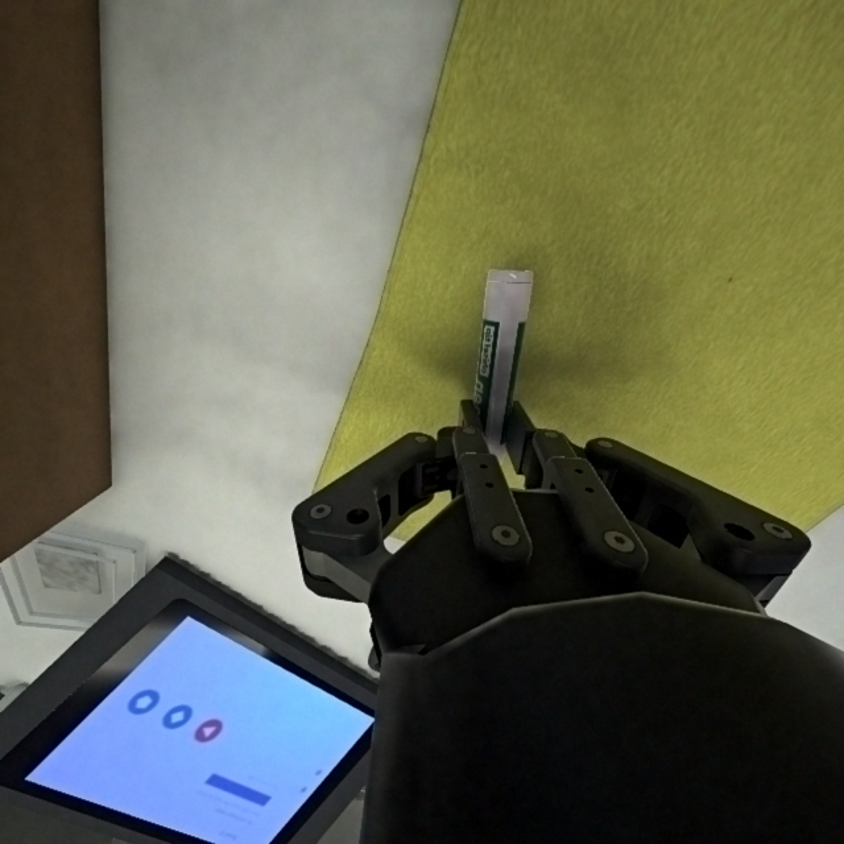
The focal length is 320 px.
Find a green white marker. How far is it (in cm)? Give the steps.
Location: (497, 369)
Endpoints: (477, 361), (518, 368)
Apparent size = sqrt((518 - 477)**2 + (368 - 361)**2) = 42 px
Actual size ~ 1.8 cm
Depth = focal length * actual size / apparent size = 320 * 1.8 / 42 = 13.7 cm
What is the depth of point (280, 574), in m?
0.269
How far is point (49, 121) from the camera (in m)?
0.125
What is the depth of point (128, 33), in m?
0.129
